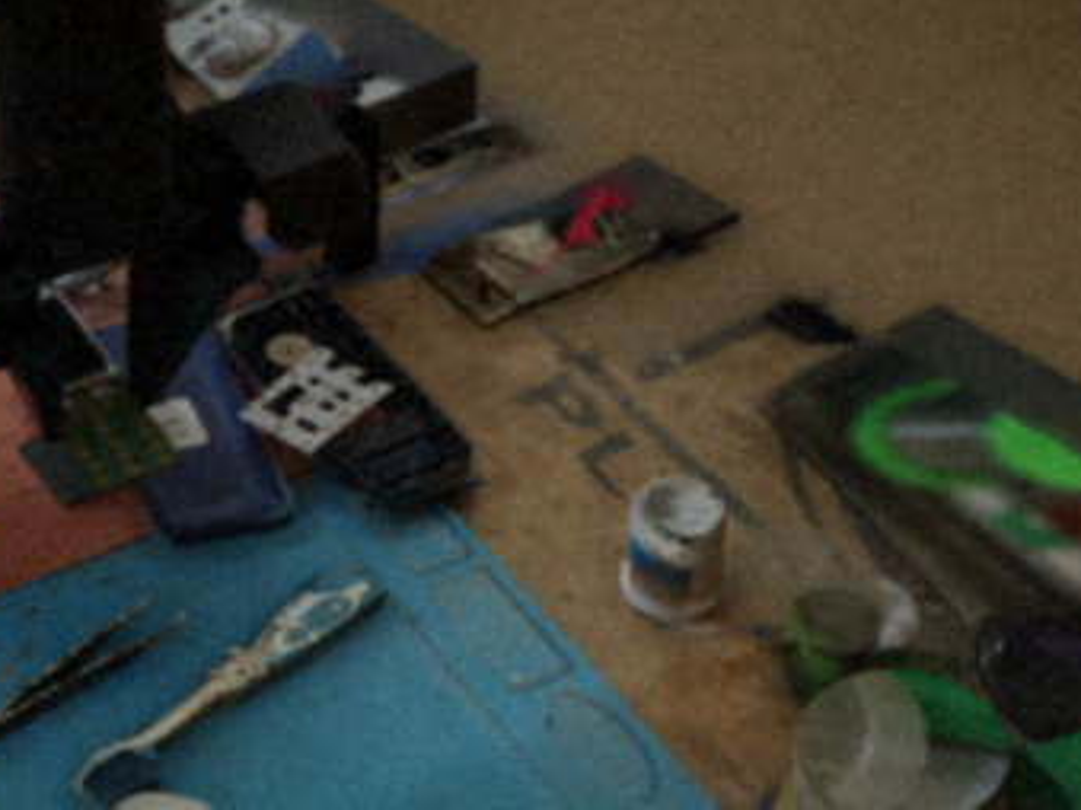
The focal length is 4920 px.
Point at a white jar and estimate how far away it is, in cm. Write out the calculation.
Position in the image: (677, 556)
Edge pixels: (674, 475), (674, 628)
Size in pixels = 628 - 475 = 153 px
True size ≈ 5.3 cm
Depth = focal length · true size / size in pixels = 4920 · 5.3 / 153 = 170.4 cm
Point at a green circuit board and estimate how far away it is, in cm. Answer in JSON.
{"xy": [125, 438], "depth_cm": 167.2}
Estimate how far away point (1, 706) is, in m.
1.655
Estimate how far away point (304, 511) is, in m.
1.741
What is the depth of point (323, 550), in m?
1.726
